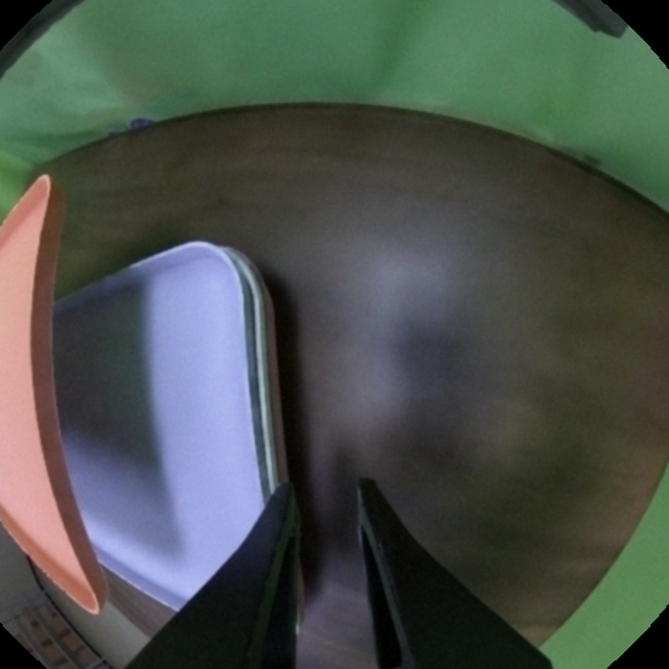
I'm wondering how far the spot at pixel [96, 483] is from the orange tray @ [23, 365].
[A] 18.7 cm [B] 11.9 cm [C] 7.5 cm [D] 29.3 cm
B
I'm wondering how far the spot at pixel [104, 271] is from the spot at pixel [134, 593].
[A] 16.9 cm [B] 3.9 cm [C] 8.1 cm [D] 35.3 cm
D
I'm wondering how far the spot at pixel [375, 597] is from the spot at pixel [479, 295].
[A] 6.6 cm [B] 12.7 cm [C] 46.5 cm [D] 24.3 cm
B
